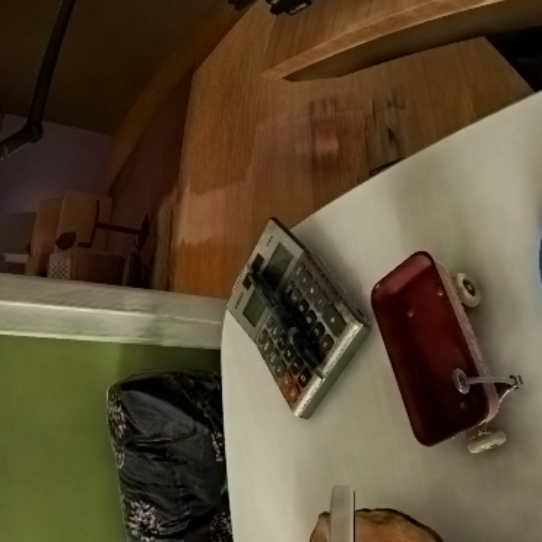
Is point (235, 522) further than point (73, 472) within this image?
No

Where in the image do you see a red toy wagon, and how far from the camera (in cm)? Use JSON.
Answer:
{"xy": [433, 336], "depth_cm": 23.7}

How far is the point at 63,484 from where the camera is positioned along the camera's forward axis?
0.81 metres

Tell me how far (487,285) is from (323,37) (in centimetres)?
32.1

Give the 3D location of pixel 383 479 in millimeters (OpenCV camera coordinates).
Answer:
(74, 141, 276)

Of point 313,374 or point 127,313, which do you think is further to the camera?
point 127,313

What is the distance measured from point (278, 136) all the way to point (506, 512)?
6.210 ft

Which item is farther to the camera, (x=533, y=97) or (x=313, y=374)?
(x=313, y=374)

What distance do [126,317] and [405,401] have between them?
845 millimetres

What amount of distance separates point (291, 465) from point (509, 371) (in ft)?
0.72

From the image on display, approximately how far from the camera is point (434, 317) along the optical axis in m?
0.24

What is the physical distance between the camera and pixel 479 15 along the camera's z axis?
31.3 cm

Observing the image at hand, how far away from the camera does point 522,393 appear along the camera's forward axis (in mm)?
207

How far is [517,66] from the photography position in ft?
1.25

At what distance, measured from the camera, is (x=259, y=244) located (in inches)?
16.14

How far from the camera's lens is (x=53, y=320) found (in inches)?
34.66

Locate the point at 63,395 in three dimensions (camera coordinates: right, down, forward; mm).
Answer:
(-450, 238, 875)

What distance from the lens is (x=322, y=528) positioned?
0.815 ft
